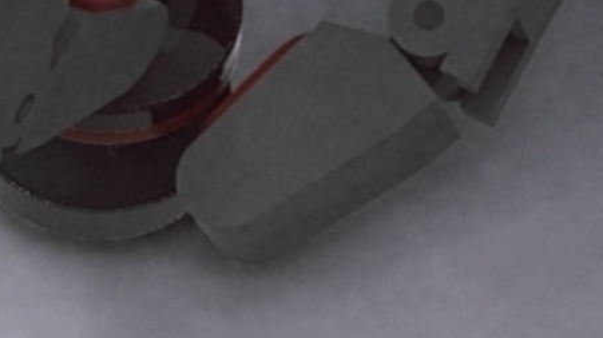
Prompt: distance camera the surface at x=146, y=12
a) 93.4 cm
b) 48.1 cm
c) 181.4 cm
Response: a)

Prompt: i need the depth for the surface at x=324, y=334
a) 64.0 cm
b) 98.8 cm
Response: b)

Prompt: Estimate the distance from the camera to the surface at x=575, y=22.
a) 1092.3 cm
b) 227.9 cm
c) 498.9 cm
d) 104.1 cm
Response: d)

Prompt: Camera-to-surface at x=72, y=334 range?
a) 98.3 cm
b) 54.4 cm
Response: a)

